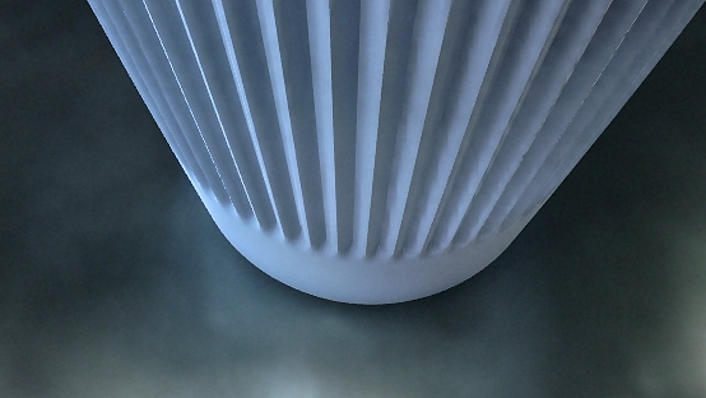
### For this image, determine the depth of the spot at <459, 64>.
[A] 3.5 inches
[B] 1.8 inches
[A]

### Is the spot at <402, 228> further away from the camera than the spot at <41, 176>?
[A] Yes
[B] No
[B]

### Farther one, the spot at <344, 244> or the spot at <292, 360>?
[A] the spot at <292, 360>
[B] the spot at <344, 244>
[A]

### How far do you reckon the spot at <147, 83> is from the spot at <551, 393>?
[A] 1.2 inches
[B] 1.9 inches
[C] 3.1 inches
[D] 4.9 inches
[C]

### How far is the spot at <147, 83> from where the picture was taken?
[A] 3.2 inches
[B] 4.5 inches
[B]

